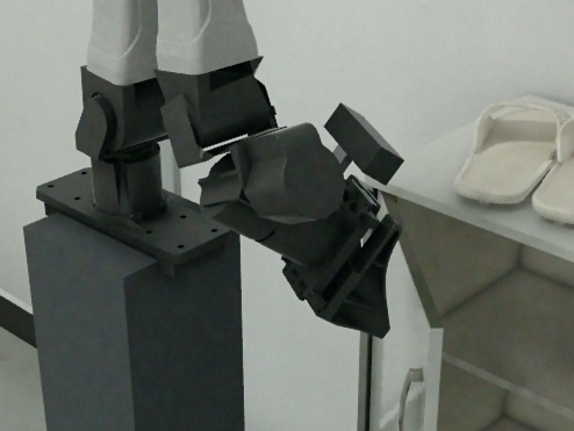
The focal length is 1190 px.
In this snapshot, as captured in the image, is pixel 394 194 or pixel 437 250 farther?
pixel 437 250

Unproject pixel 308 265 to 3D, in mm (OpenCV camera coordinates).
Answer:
(18, 41, 972)

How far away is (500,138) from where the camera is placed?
52.08 inches

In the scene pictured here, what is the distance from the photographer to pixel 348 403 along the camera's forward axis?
1929mm

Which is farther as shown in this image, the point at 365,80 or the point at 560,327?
the point at 365,80

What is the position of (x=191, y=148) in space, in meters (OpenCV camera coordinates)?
(-0.073, -0.051, 0.909)

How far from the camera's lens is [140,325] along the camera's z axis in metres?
1.04

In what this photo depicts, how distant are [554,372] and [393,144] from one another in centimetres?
45.5

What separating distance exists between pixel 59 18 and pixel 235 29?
129.5 centimetres

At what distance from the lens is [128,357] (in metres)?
1.04

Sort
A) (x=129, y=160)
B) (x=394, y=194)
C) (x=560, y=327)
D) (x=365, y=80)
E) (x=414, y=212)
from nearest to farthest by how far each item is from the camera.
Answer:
1. (x=129, y=160)
2. (x=394, y=194)
3. (x=414, y=212)
4. (x=560, y=327)
5. (x=365, y=80)

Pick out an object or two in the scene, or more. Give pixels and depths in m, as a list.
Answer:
- white slipper (526,152): 1.286 m

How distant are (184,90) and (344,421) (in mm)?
1141

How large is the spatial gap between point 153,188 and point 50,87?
1222 millimetres

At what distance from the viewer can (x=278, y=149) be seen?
863mm

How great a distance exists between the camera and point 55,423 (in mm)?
1177

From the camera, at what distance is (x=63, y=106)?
2211mm

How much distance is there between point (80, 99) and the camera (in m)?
2.17
